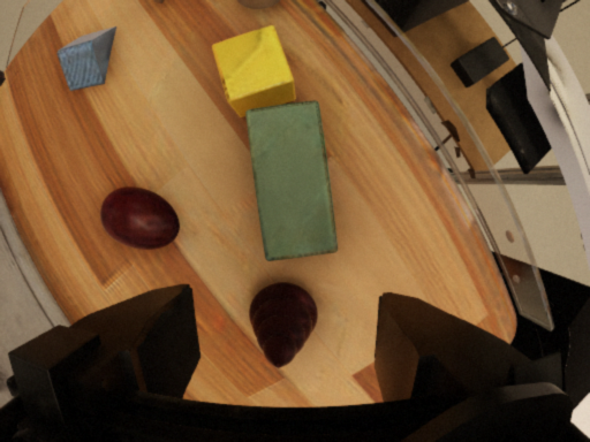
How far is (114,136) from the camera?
13.9 cm

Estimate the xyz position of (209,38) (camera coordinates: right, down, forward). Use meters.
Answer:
(-0.046, -0.098, 0.133)

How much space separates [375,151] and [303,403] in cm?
15.0

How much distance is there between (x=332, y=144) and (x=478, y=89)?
1.799 ft

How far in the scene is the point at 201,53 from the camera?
0.439ft

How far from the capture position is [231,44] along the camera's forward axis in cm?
10.6

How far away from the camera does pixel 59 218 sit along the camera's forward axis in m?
0.14

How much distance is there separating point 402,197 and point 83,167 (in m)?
0.18

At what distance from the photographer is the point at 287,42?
13.3 centimetres

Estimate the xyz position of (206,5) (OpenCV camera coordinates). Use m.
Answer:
(-0.050, -0.122, 0.130)

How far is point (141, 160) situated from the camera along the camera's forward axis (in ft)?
0.46

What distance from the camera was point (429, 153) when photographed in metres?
0.14

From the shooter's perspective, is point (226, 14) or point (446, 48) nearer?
point (226, 14)

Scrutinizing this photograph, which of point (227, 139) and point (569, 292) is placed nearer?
point (227, 139)

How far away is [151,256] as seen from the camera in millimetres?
146

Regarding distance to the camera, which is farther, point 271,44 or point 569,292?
point 569,292

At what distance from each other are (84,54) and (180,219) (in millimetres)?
113

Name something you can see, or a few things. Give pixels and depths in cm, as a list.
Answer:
- dark red cone [270, 318]: 11.6 cm
- blue triangular roof block [82, 61]: 12.0 cm
- yellow block [258, 75]: 10.8 cm
- dark red egg [137, 225]: 12.9 cm
- green arch block [288, 164]: 11.2 cm
